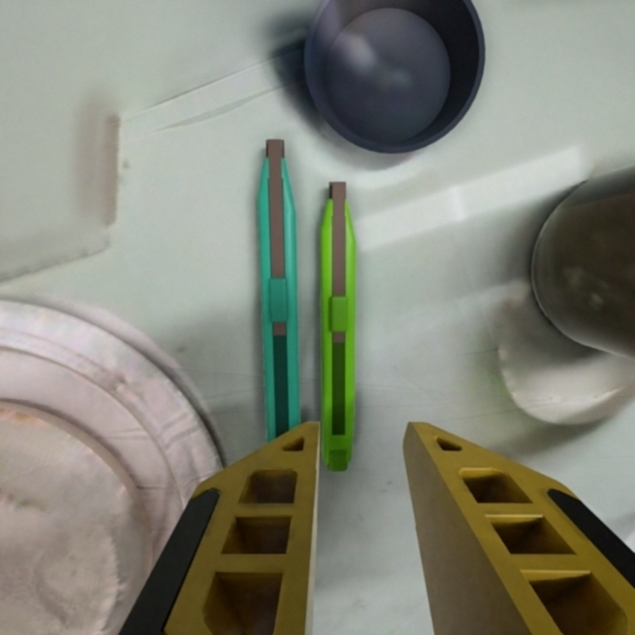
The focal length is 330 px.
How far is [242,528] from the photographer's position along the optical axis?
6.6cm

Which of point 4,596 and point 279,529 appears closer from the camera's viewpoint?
point 279,529

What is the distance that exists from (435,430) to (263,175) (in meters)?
0.098

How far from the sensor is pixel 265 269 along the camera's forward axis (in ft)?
0.396

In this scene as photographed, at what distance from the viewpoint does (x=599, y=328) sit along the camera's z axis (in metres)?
0.106

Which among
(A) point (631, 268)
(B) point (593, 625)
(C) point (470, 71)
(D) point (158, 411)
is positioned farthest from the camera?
(D) point (158, 411)

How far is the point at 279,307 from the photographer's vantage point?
12.0 centimetres

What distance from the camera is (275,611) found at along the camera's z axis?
6.5cm

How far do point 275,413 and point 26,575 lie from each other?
4.08 inches

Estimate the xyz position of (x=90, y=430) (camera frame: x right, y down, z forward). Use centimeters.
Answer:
(-8.9, 4.4, 13.1)

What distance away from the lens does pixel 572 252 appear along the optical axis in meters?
0.108

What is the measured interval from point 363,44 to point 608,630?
0.514 feet

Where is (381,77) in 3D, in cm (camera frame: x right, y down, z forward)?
(2.2, -8.4, 11.7)

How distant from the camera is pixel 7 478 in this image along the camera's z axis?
0.371ft

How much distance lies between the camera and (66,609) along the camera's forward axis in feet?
0.399

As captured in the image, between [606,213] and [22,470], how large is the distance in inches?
7.99

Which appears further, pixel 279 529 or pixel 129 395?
pixel 129 395
